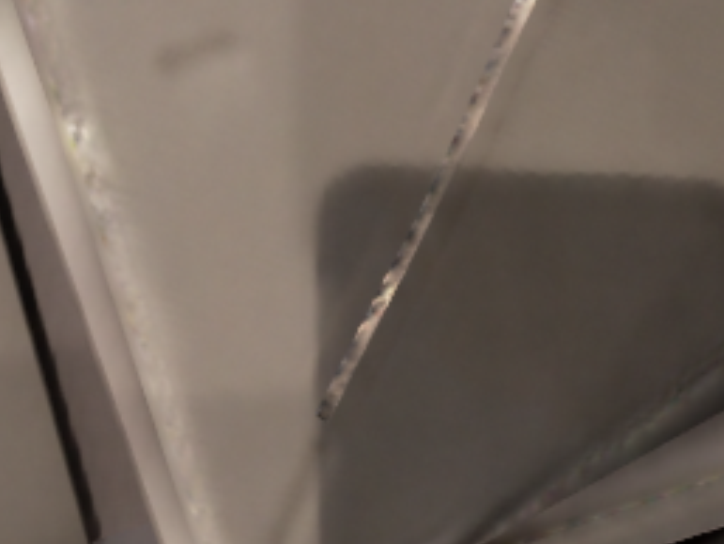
What depth would a depth sensor at the camera report for the spot at pixel x=449, y=376?
Options: 11.8 cm | 5.2 cm | 7.8 cm
11.8 cm
What distance separates the spot at pixel x=260, y=156 from the spot at pixel x=449, y=376?
Options: 7.6 cm | 3.7 cm | 15.5 cm | 1.8 cm
1.8 cm
What's the difference between how far the spot at pixel x=12, y=427 is and how far the spot at pixel x=77, y=26 is from the camera?
Options: 1.4 cm | 8.4 cm | 4.6 cm | 2.5 cm
2.5 cm
Please compute the straight-line distance between the spot at pixel x=221, y=207 and the spot at pixel x=350, y=396.
1.4 cm
Would you say the spot at pixel x=167, y=66 sits under 5 cm away from the camera?
Options: Yes | No
No
Depth estimate for the spot at pixel x=221, y=207, please.
Options: 10.9 cm | 22.5 cm
10.9 cm
I want to know how far the spot at pixel x=167, y=66 is from the spot at pixel x=77, y=26.
0.6 cm
